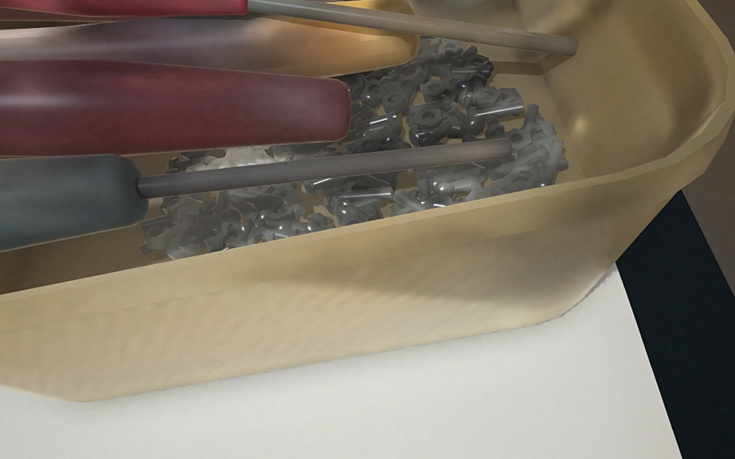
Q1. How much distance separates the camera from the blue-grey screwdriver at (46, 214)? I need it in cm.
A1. 10.6

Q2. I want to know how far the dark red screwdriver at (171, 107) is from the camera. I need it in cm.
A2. 12.9

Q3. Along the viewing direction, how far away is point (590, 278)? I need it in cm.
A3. 11.4

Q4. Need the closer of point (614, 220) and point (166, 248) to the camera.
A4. point (614, 220)

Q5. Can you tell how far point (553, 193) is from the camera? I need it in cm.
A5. 8.3

